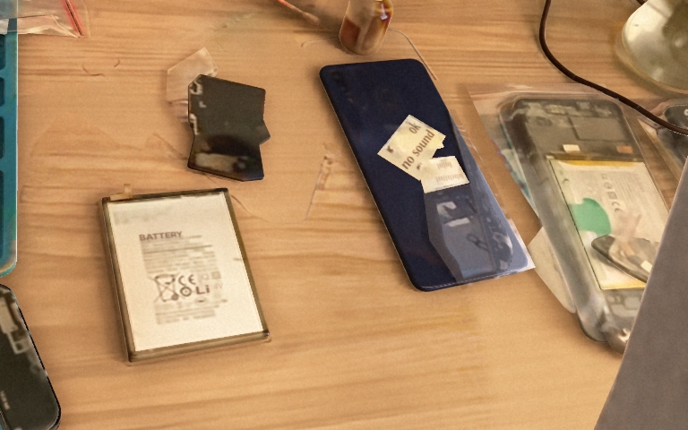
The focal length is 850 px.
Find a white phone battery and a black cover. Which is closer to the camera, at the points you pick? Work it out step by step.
White phone battery: pixel (169, 242), depth ≈ 39.0 cm
Black cover: pixel (235, 122), depth ≈ 44.6 cm
Comparison: 39.0 < 44.6
Closer to the camera: white phone battery
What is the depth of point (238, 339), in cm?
37.0
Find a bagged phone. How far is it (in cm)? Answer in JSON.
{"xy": [606, 256], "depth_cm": 43.9}
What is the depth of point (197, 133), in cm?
43.3
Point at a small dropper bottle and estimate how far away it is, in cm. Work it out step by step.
Location: (372, 18)
Edges: (344, 18), (386, 31)
Size in pixels = sqrt((386 - 344)^2 + (31 - 18)^2) = 44 px
Actual size ≈ 2.6 cm
Depth = focal length * actual size / size in pixels = 850 * 2.6 / 44 = 50.2 cm
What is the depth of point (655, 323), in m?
0.170
